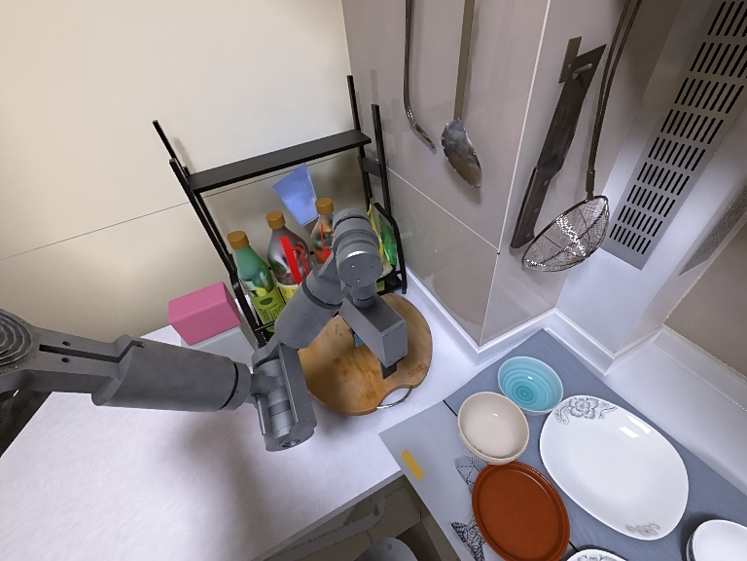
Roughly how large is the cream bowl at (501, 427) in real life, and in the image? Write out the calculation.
True size ≈ 12.7 cm
Edges: (468, 451), (516, 404)
Size in the image = √((516 − 468)² + (451 − 404)²) = 67 px
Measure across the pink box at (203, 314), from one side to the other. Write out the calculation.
True size ≈ 10.4 cm
Edges: (194, 292), (212, 336)
Size in the image = √((212 − 194)² + (336 − 292)²) = 48 px
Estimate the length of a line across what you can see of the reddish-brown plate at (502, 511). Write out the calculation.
True size ≈ 15.0 cm
Edges: (472, 510), (567, 510)
Size in the image = 567 − 472 = 95 px
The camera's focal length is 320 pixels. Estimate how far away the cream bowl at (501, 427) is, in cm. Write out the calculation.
Depth = focal length × true size / size in the image = 320 × 12.7 / 67 = 60.7 cm
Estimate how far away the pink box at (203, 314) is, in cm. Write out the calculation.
Depth = focal length × true size / size in the image = 320 × 10.4 / 48 = 69.3 cm
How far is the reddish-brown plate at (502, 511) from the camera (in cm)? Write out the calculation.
Depth = focal length × true size / size in the image = 320 × 15.0 / 95 = 50.5 cm
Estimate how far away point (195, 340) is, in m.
0.690
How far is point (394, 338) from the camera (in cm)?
47.4
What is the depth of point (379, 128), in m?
0.688
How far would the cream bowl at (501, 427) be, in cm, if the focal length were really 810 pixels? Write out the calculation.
Depth = focal length × true size / size in the image = 810 × 12.7 / 67 = 153.5 cm
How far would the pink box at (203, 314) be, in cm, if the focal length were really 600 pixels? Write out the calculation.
Depth = focal length × true size / size in the image = 600 × 10.4 / 48 = 130.0 cm
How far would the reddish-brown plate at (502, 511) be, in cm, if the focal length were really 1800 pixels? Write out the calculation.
Depth = focal length × true size / size in the image = 1800 × 15.0 / 95 = 284.2 cm
